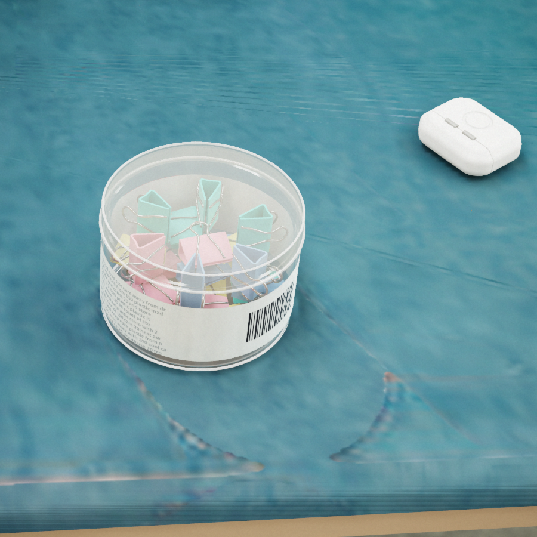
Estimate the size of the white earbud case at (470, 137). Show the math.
Physical size ≈ 5.5 cm
Opposite edges: (431, 109), (507, 163)
Size in pixels = √((507 − 431)² + (163 − 109)²) = 93 px
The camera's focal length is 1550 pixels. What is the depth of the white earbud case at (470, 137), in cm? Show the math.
Distance from the camera = focal length × physical size ÷ size in pixels = 1550 × 5.5 ÷ 93 = 91.7 cm
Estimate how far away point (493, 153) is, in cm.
88.5
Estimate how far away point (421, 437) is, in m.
0.744
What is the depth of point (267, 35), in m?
0.988
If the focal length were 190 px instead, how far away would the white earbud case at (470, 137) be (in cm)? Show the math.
Distance from the camera = focal length × physical size ÷ size in pixels = 190 × 5.5 ÷ 93 = 11.2 cm
